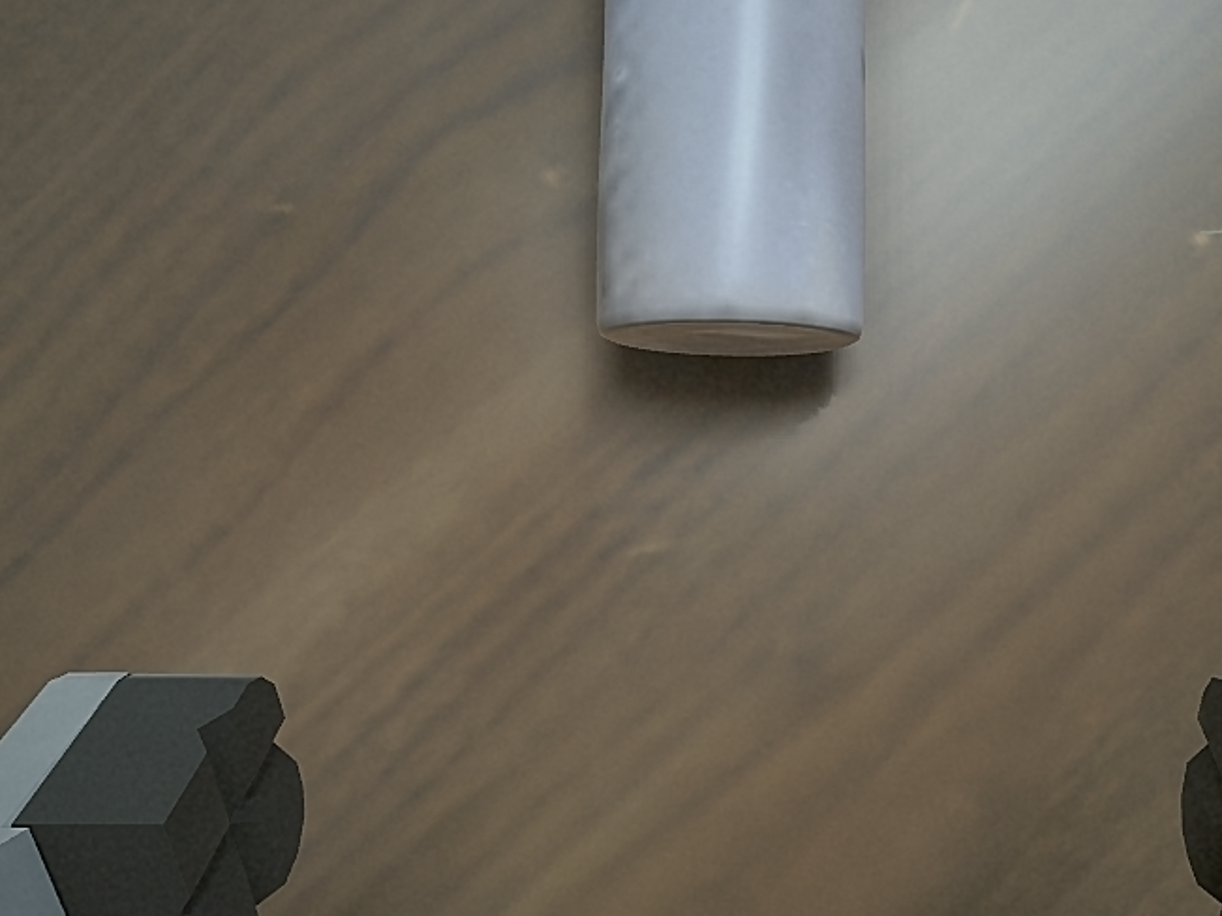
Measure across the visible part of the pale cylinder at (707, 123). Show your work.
Real span ≈ 3.4 cm
Edges: (601, 122), (865, 125)
Span in pixels = √((865 − 601)² + (125 − 122)²) = 264 px
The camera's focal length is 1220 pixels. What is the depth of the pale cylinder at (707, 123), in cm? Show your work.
Depth = focal length × real span / span in pixels = 1220 × 3.4 / 264 = 15.7 cm
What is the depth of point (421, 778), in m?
0.174
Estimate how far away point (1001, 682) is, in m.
0.174
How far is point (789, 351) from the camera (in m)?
0.171
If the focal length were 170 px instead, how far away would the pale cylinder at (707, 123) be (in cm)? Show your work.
Depth = focal length × real span / span in pixels = 170 × 3.4 / 264 = 2.2 cm
